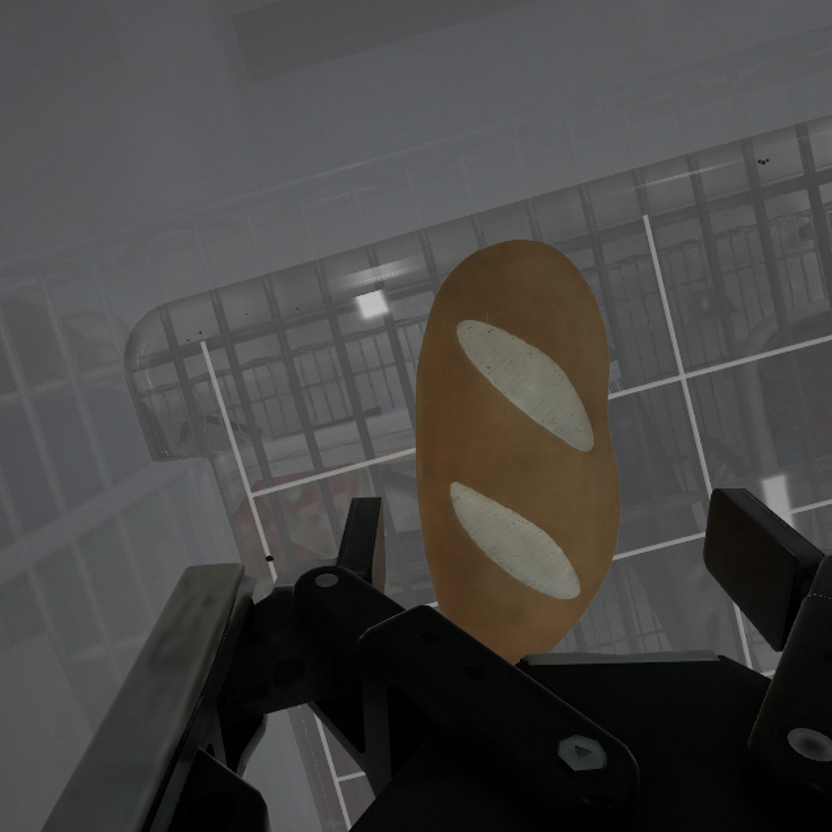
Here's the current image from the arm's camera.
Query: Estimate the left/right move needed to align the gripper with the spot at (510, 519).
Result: left: 5 millimeters
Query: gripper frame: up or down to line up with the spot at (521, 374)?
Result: up
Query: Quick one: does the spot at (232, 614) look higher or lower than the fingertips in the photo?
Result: lower
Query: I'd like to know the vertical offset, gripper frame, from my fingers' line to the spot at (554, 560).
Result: down: 23 millimeters
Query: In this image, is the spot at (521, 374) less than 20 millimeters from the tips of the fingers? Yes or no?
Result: no
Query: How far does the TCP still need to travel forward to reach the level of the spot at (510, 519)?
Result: about 14 millimeters
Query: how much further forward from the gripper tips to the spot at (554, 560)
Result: about 14 millimeters
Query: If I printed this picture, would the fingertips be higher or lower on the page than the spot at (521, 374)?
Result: lower
